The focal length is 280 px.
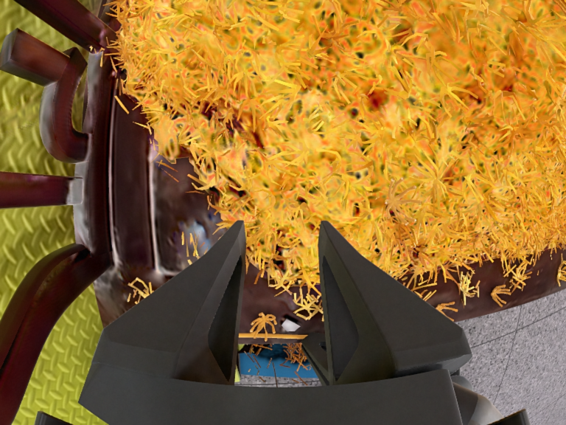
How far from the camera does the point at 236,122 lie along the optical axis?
0.192 m

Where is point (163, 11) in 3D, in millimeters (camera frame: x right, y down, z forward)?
(-79, -134, 138)

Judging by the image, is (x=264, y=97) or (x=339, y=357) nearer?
(x=339, y=357)

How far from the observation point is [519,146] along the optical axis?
135 millimetres

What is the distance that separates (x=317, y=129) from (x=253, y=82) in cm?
4.7

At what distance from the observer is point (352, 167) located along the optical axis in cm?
17.1

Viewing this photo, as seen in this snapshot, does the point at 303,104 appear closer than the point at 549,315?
Yes

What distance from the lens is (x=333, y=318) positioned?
0.096 meters

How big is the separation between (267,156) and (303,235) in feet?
0.210

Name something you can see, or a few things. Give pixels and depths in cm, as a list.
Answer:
- orange floret (261,322): 22.1 cm

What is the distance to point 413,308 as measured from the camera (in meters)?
0.055

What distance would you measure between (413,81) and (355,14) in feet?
0.172

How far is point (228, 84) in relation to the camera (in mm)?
151

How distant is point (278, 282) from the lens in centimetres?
21.7

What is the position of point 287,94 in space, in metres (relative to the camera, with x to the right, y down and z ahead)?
(0.003, -0.072, 0.159)

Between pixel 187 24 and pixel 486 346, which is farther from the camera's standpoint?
pixel 486 346

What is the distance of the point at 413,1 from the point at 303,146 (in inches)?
4.44

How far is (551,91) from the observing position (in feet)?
0.314
